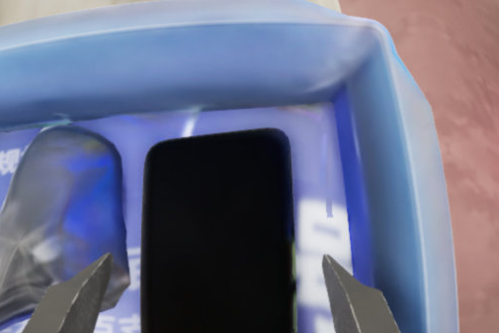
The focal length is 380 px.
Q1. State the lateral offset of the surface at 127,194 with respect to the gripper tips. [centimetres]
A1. left 5.0 centimetres

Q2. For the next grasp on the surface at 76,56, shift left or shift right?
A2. left

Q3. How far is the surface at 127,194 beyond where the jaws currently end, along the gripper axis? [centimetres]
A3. 4.4 centimetres

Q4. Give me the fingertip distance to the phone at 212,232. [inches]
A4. 1.1 inches

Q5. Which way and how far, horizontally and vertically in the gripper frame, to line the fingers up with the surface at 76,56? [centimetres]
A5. left 6.0 centimetres, up 8.0 centimetres

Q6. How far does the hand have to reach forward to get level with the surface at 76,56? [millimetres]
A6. 21 millimetres

